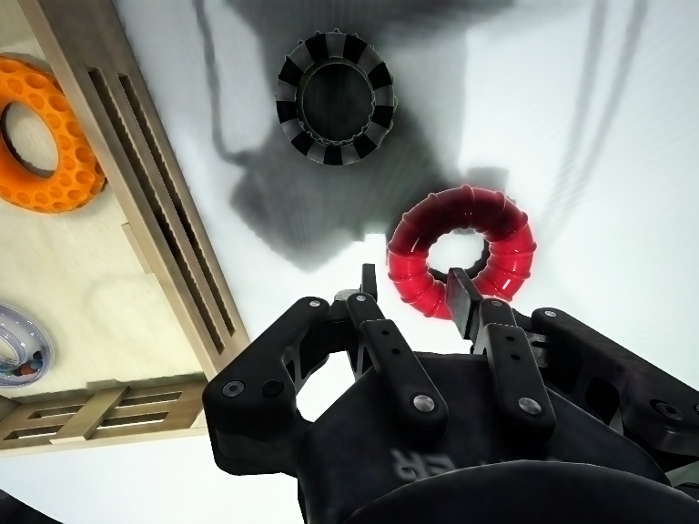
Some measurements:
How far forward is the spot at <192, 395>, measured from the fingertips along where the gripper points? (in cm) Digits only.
3.3
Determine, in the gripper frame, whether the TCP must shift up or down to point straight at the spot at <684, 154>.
up
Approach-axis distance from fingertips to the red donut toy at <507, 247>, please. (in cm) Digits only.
2.6
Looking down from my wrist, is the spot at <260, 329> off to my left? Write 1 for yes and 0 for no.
1
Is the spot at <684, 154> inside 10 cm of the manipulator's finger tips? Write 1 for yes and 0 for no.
0
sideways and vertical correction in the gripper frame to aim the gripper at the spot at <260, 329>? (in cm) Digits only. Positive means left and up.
[10.9, -7.5]
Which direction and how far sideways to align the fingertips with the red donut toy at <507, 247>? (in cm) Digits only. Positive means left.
-6.3
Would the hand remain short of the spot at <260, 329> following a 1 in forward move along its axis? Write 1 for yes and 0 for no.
1
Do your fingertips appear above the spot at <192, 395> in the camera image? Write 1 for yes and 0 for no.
1
